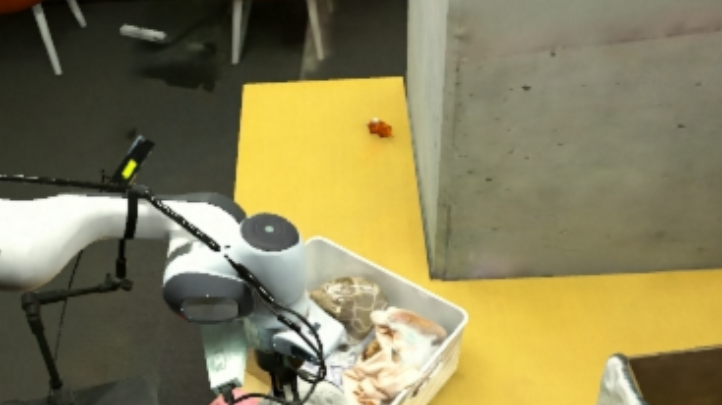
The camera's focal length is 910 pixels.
The surface at 416,26 — depth (m)?
Measured from the camera, the surface at 416,26 is 2.20 meters away.

For this image, is the camera closer to the surface at 683,394 or not, when compared with the surface at 650,272?
Yes.

distance camera the surface at 172,248
Report lengths in m.
As far as I can tell, the surface at 172,248 is 1.12 meters from the camera.

Checking: how far is the surface at 63,256 from my camera right now (m)?
The range from the camera to the surface at 63,256 is 1.08 meters.

How far is the surface at 441,248 from me, looking through this camera (m)?
The camera sees the surface at 441,248 at a depth of 1.97 meters.

what is distance of the surface at 541,374 to the camera
Report lengths in m.
The estimated depth of the surface at 541,374 from the camera is 1.84 meters.

Based on this photo, what's the distance between the surface at 441,248 and the surface at 63,256 (m)?
The real-world distance between the surface at 441,248 and the surface at 63,256 is approximately 1.03 meters.

